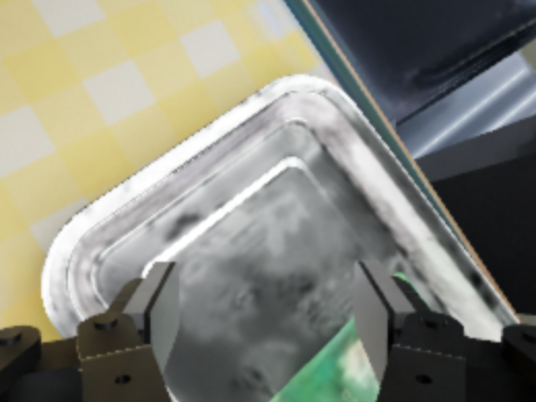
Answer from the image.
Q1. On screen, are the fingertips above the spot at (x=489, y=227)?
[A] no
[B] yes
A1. A

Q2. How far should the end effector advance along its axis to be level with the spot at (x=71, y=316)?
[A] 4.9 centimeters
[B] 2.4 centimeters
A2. A

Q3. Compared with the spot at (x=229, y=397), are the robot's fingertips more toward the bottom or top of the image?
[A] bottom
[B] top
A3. B

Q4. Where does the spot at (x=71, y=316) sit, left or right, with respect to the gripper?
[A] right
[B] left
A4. B

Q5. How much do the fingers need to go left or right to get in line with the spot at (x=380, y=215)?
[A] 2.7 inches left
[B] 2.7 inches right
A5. B

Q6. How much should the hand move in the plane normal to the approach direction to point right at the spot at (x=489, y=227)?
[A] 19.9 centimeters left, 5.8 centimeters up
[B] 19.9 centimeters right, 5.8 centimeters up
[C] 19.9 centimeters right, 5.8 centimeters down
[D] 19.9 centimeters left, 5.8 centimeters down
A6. C

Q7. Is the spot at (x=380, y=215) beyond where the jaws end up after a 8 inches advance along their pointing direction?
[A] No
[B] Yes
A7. A

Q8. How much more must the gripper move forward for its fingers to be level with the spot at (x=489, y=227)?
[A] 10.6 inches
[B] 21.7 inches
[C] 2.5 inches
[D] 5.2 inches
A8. A

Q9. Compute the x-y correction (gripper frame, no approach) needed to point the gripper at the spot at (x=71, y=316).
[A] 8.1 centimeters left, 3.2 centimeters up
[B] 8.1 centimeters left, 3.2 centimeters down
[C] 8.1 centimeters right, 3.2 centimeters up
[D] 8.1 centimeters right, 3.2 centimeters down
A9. B

